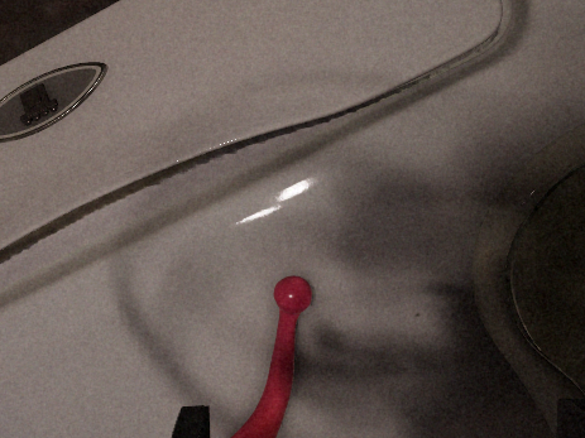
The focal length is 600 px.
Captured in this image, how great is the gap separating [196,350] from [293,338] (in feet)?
0.18

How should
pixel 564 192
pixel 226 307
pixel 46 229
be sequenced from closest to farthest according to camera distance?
pixel 564 192 → pixel 226 307 → pixel 46 229

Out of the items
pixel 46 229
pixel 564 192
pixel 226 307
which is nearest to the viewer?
pixel 564 192

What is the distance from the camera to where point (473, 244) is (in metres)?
0.32

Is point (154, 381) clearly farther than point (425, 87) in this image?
Yes

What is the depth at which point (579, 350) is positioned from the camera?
32.6 cm

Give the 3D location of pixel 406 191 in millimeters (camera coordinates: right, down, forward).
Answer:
(59, -15, 314)

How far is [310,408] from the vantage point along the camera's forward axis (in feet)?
1.15

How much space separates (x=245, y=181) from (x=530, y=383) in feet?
0.64

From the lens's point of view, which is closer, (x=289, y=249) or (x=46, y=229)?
(x=289, y=249)

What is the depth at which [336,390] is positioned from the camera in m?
0.35

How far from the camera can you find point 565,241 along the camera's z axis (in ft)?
1.02

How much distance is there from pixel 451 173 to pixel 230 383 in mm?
168

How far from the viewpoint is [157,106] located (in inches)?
13.21

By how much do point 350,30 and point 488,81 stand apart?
0.251ft

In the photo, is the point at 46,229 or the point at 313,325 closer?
the point at 313,325

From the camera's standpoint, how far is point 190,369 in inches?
13.35

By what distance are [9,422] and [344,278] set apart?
0.690ft

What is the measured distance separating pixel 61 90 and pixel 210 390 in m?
0.20

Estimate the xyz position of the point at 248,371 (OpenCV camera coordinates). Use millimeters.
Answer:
(-25, 86, 341)

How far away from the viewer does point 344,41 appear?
0.32 meters

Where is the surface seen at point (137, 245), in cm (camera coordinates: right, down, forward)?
(-8.5, 1.5, 32.5)

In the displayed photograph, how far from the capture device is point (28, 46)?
1149 mm
